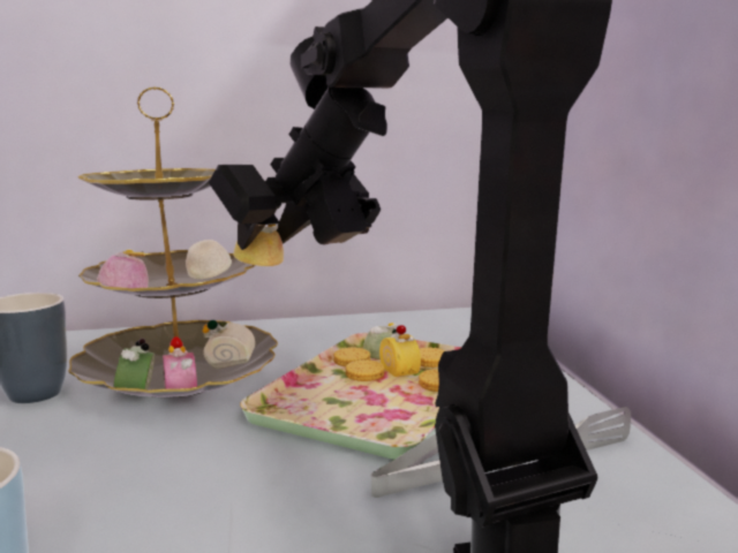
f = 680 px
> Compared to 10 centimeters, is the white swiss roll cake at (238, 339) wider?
No
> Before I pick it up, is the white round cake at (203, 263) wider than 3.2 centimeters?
Yes
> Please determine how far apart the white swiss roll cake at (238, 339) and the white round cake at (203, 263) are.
About 10.4 centimeters
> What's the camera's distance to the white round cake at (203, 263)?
About 84.4 centimeters
